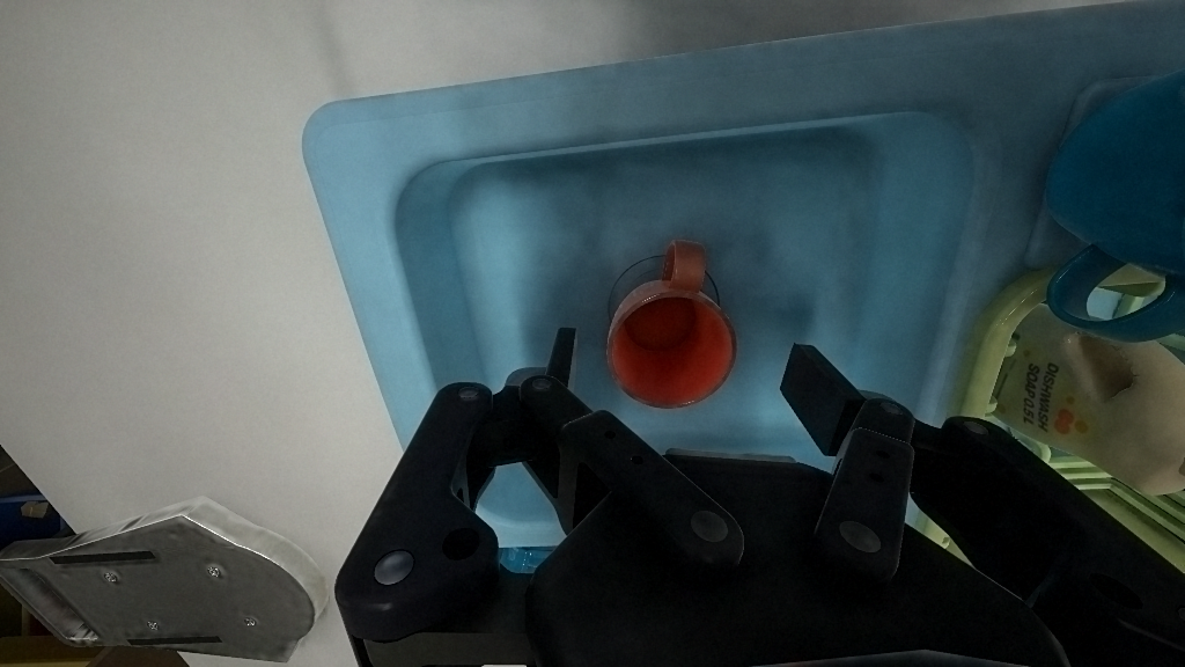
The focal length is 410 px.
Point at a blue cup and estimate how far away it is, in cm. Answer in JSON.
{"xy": [1120, 205], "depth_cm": 10.4}
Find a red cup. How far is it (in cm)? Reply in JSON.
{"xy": [674, 335], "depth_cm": 22.6}
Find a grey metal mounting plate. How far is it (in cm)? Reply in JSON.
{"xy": [191, 583], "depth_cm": 35.7}
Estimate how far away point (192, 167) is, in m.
0.236
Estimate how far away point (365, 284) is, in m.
0.155
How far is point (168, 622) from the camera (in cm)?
38.2
